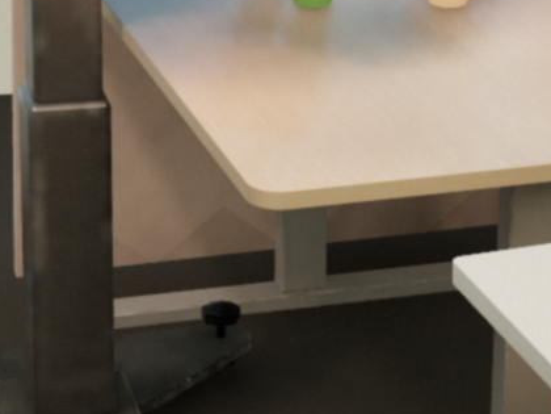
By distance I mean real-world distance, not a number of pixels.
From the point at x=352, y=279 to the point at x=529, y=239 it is 1.20 meters.
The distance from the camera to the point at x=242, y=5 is 4.04 meters.
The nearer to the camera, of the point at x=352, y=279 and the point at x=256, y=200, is the point at x=256, y=200.
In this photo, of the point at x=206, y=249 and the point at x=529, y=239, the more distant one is the point at x=206, y=249.
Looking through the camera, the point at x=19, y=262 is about 4.98 meters away.
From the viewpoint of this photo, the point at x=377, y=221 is 5.17 meters away.
